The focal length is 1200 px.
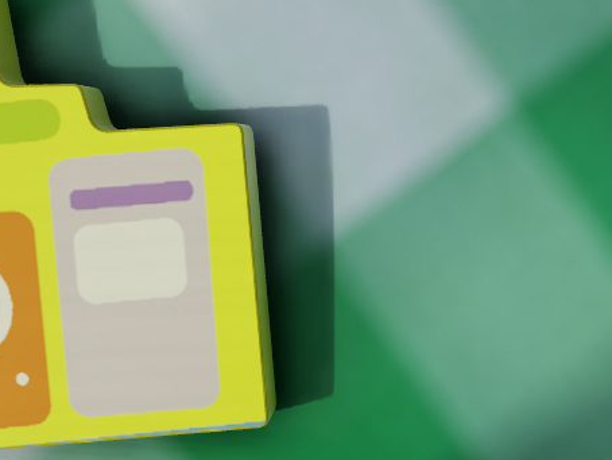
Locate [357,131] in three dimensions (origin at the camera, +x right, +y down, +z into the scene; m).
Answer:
(0.006, -0.010, 0.128)

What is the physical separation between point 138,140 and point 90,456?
0.036m

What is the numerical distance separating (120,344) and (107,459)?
0.64 inches

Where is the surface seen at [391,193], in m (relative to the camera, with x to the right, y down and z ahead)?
(0.009, -0.004, 0.128)

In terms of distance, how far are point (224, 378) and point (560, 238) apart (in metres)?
0.038

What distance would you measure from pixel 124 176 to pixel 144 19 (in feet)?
0.063

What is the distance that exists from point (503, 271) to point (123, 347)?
0.041m

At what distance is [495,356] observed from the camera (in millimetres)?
128

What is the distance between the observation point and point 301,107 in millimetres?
129

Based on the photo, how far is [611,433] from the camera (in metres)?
0.127

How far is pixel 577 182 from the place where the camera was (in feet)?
0.415

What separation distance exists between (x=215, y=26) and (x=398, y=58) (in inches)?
0.78

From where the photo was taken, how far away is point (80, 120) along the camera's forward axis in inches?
4.77

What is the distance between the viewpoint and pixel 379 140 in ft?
0.421

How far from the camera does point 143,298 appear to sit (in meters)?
0.122

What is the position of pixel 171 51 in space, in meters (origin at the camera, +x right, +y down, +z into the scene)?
(-0.014, -0.019, 0.130)

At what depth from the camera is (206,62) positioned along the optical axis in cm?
13.0

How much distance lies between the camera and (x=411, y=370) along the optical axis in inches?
5.05
